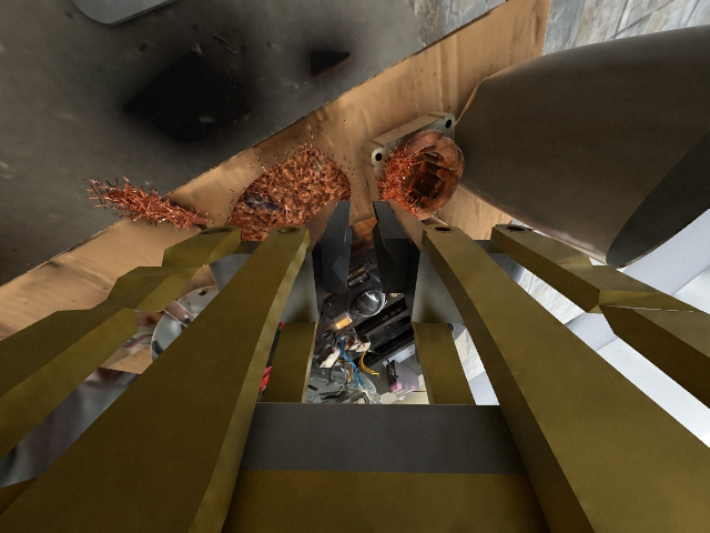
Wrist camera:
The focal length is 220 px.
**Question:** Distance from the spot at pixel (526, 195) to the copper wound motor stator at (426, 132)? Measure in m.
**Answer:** Approximately 0.086 metres.

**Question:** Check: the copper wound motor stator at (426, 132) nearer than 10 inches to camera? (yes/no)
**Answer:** Yes.

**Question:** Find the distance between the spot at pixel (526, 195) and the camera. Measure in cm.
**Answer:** Approximately 15.9 centimetres.

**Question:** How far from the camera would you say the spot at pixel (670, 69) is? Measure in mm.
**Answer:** Approximately 101 millimetres.

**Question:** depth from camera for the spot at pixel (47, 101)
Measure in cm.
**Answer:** Approximately 38.2 centimetres.

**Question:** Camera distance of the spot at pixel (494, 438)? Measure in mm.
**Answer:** Approximately 19 millimetres.

